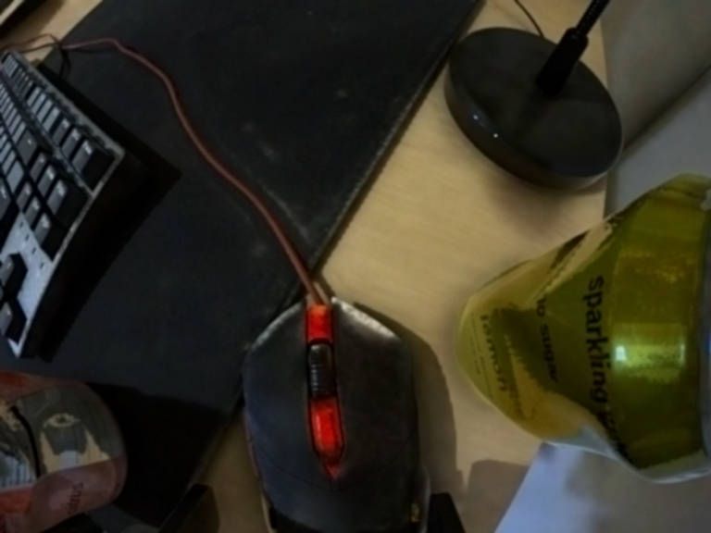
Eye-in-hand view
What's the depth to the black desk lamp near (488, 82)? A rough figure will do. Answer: It's 6 inches away.
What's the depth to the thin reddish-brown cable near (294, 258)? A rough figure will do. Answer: It's 5 inches away.
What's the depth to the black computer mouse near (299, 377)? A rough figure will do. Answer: It's 4 inches away.
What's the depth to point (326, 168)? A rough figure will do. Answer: It's 6 inches away.
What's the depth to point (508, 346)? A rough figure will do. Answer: It's 3 inches away.
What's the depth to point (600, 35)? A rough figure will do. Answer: It's 8 inches away.
